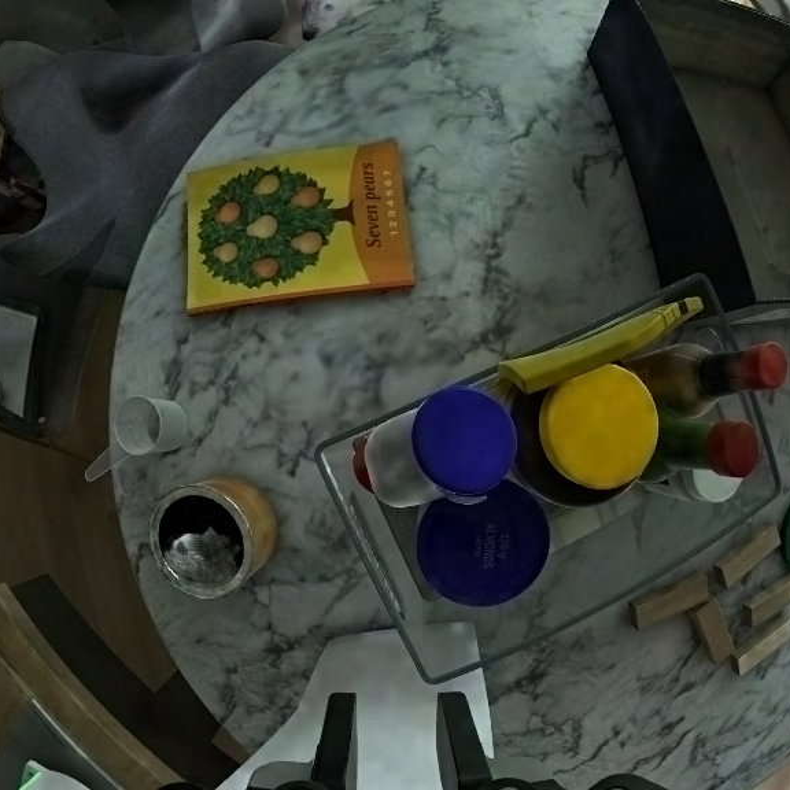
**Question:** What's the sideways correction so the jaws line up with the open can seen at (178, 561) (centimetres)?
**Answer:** Left 16 centimetres

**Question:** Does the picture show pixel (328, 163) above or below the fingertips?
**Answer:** Above

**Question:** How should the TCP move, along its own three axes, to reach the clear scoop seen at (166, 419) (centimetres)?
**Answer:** Left 17 centimetres, up 8 centimetres, forward 23 centimetres

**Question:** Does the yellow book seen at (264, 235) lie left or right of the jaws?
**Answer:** Left

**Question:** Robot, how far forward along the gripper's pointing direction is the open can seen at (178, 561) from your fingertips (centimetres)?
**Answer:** 21 centimetres

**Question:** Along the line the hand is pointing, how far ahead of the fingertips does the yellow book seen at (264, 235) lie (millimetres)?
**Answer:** 250 millimetres

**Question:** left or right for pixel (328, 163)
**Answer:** Left

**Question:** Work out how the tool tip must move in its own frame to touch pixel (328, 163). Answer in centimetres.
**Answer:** Left 5 centimetres, up 30 centimetres, forward 24 centimetres

